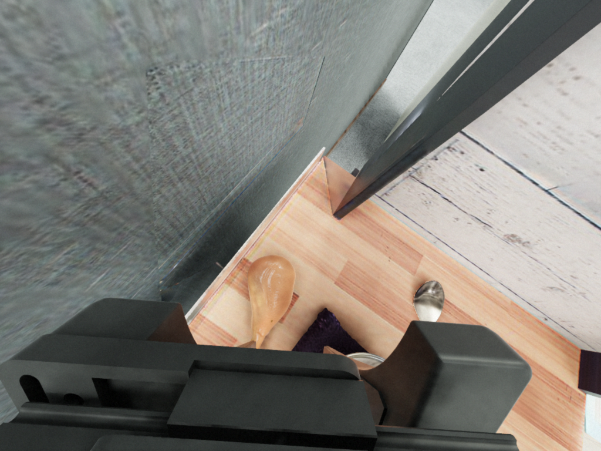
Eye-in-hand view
### Is it the case that point 384,91 is closer to the camera than the spoon at 432,296?
no

### Point 334,195 and the spoon at 432,296: distance in m? Answer in a sentence.
A straight line from point 334,195 to the spoon at 432,296 would be 0.156 m long.

### Tell me which of point 148,30 and point 463,263 sits nearer to the lens. Answer in a sentence.
Measured from the camera, the closer of point 148,30 and point 463,263 is point 148,30.

### Compute the depth of point 532,312 in camera coordinates. In m, please. Answer in a sentence.
Point 532,312 is at a depth of 0.253 m.

### Tell me the distance from the viewpoint to point 334,195. In m, please. Answer in a sentence.
Point 334,195 appears at a camera distance of 0.252 m.

### From the camera, how far is point 594,408 in m? Answer in a sentence.
Point 594,408 has a depth from the camera of 0.236 m.

### Point 102,121: more than 0.06 m from the lens or not?
yes

